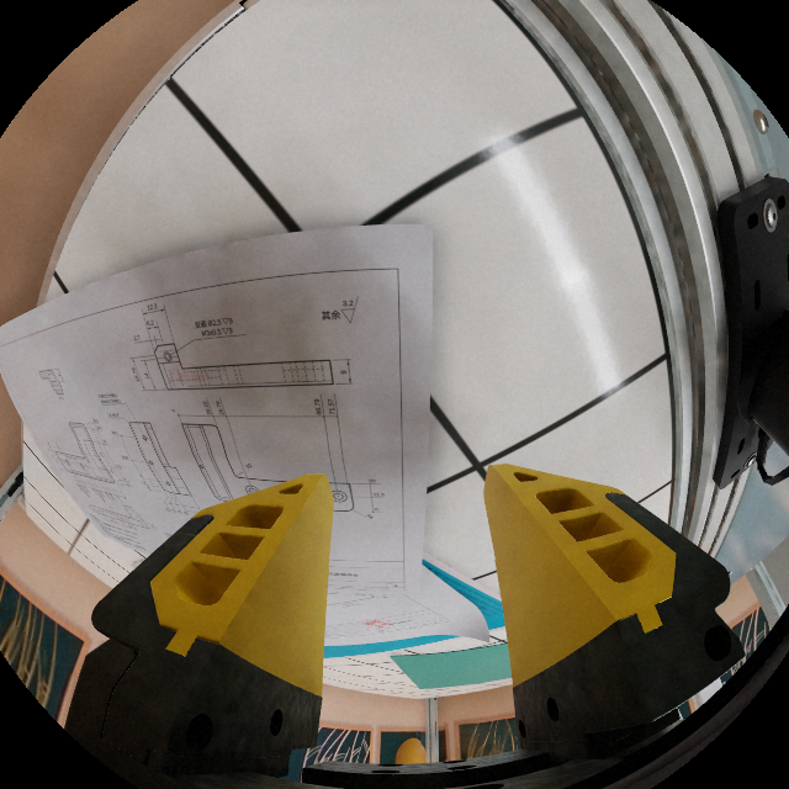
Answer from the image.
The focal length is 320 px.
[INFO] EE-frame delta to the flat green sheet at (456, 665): Right by 0.08 m, down by 0.42 m, forward by 0.02 m
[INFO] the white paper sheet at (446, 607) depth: 0.21 m
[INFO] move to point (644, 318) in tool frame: Right by 0.09 m, up by 0.05 m, forward by 0.03 m
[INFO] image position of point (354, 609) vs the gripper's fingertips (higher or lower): Lower
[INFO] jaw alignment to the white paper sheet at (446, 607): Right by 0.04 m, down by 0.17 m
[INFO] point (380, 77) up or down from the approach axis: Up
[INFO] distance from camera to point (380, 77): 0.06 m
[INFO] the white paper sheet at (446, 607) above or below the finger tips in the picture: Below
